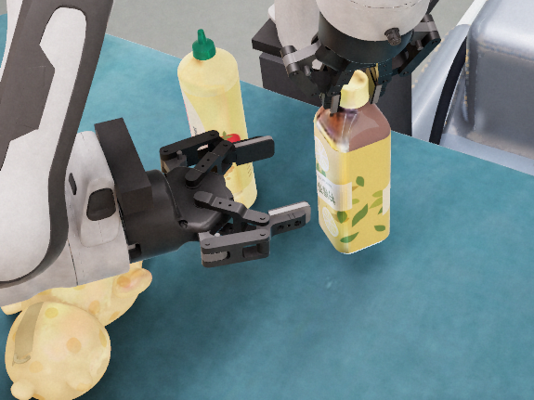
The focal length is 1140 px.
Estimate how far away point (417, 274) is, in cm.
114.8
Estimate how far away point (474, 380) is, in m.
1.06
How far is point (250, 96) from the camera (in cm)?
134.8
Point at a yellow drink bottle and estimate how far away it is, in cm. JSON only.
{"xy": [339, 150], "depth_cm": 101.5}
